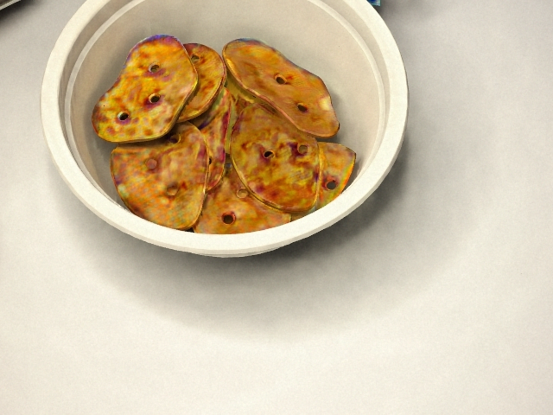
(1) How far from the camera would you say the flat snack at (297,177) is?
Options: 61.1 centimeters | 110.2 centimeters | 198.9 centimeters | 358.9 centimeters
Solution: 110.2 centimeters
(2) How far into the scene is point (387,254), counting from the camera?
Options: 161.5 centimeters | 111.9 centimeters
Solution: 111.9 centimeters
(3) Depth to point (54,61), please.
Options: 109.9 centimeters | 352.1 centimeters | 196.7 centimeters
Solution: 109.9 centimeters
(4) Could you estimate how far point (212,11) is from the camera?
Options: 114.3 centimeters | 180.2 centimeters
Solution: 114.3 centimeters
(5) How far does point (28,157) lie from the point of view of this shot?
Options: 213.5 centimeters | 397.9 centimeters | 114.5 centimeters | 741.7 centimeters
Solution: 114.5 centimeters
